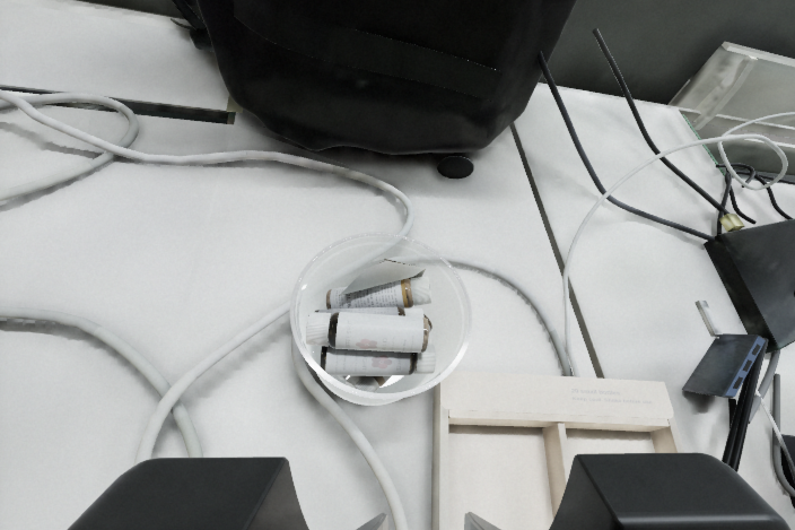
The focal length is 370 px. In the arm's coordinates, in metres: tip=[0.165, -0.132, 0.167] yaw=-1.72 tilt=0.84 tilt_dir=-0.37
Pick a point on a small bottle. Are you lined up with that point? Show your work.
Small bottle: pixel (399, 336)
Going straight down, the gripper lands at: (379, 508)
Offset right in the image: about -0.002 m
Offset up in the image: about 0.096 m
Image right, in the arm's axes = (cos(yaw), sin(yaw)) = (cos(-1.72), sin(-1.72)) = (-0.149, -0.989)
Image up, in the arm's axes = (-sin(yaw), cos(yaw)) = (0.989, -0.149)
Move = offset right * image right + offset up * image up = -0.002 * (-0.149, -0.989) + 0.096 * (0.989, -0.149) = (0.095, -0.012) m
Goal = tip + move = (0.165, -0.132) + (0.095, -0.012) = (0.260, -0.144) m
Distance to move = sqrt(0.095^2 + (-0.012)^2) = 0.096 m
Lined up (within 0.02 m)? 0.096 >= 0.02, so no
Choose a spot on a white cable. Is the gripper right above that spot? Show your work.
White cable: pixel (92, 329)
Going straight down, the gripper lands at: (379, 508)
Offset right in the image: about -0.193 m
Offset up in the image: about 0.101 m
Image right, in the arm's axes = (cos(yaw), sin(yaw)) = (cos(-1.72), sin(-1.72)) = (-0.149, -0.989)
Image up, in the arm's axes = (-sin(yaw), cos(yaw)) = (0.989, -0.149)
Move = offset right * image right + offset up * image up = -0.193 * (-0.149, -0.989) + 0.101 * (0.989, -0.149) = (0.129, 0.176) m
Goal = tip + move = (0.165, -0.132) + (0.129, 0.176) = (0.294, 0.044) m
Distance to move = sqrt(0.129^2 + 0.176^2) = 0.218 m
Lined up (within 0.02 m)? 0.218 >= 0.02, so no
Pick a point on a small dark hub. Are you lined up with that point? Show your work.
Small dark hub: pixel (711, 371)
Going straight down, the gripper lands at: (379, 508)
Offset right in the image: about 0.313 m
Offset up in the image: about 0.105 m
Image right, in the arm's axes = (cos(yaw), sin(yaw)) = (cos(-1.72), sin(-1.72)) = (-0.149, -0.989)
Image up, in the arm's axes = (-sin(yaw), cos(yaw)) = (0.989, -0.149)
Move = offset right * image right + offset up * image up = 0.313 * (-0.149, -0.989) + 0.105 * (0.989, -0.149) = (0.057, -0.325) m
Goal = tip + move = (0.165, -0.132) + (0.057, -0.325) = (0.222, -0.457) m
Distance to move = sqrt(0.057^2 + (-0.325)^2) = 0.330 m
Lined up (within 0.02 m)? 0.330 >= 0.02, so no
